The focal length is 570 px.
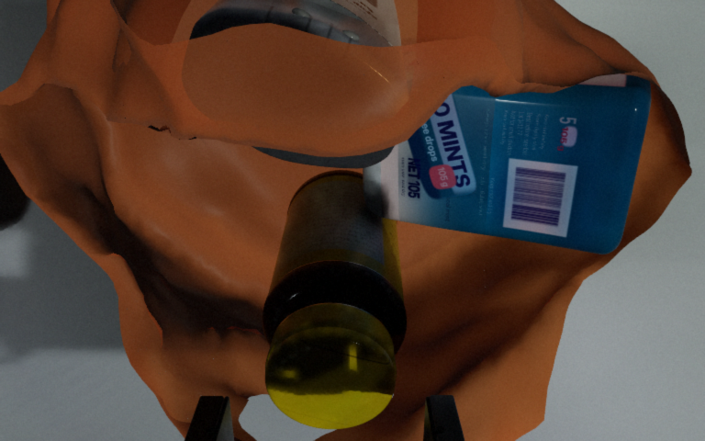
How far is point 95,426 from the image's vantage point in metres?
0.357

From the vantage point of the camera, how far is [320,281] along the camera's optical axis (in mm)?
185

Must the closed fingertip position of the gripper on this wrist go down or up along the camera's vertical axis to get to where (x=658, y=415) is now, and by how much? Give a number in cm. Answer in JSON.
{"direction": "down", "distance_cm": 6.3}

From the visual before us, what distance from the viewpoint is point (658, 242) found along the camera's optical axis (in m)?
0.275

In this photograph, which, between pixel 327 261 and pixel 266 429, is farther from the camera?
pixel 266 429

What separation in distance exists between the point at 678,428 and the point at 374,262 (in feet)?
0.873

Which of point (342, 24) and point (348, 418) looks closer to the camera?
point (342, 24)

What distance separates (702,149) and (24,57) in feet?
0.941

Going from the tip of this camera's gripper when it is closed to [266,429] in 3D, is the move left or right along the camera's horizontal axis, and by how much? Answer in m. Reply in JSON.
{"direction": "left", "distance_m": 0.047}

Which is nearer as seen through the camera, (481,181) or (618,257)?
(481,181)

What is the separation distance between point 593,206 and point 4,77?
0.234m

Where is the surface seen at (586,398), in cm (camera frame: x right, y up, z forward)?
(13.6, -10.3, 33.4)

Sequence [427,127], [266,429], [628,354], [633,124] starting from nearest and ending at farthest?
1. [633,124]
2. [427,127]
3. [628,354]
4. [266,429]

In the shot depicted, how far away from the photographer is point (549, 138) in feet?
0.595

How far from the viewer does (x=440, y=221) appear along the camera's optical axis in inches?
8.30

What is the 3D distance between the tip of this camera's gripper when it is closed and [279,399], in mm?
27

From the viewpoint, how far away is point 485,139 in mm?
190

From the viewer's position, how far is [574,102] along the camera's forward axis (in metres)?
0.174

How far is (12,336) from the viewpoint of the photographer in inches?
12.48

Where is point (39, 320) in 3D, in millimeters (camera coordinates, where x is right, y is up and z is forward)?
(-169, -54, 310)

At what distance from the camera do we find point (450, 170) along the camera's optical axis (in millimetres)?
200

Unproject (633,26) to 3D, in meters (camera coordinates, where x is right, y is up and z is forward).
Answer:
(0.108, 0.075, 0.221)

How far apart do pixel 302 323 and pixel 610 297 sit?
0.192 m

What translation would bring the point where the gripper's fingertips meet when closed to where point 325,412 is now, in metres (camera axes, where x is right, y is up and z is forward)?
(-0.002, -0.006, 0.023)

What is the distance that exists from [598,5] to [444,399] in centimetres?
16.1

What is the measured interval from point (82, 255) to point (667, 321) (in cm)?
30.2

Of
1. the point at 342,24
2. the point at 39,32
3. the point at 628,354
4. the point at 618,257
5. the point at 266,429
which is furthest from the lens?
the point at 266,429
